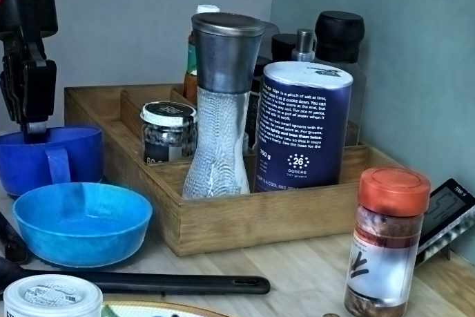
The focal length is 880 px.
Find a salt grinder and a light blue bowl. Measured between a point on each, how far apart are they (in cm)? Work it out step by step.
Salt grinder: at (216, 149), depth ≈ 80.1 cm
Light blue bowl: at (96, 215), depth ≈ 81.7 cm
Gap in the image plane ≈ 12.8 cm
Depth gap = 81.7 − 80.1 = 1.6 cm
Straight-line distance = √(gap in the image plane² + depth gap²) = √(12.8² + 1.6²) = 12.9 cm
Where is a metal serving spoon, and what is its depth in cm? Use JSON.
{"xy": [16, 244], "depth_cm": 72.9}
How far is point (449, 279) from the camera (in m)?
0.81
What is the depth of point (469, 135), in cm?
83.3
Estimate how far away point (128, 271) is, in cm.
75.5
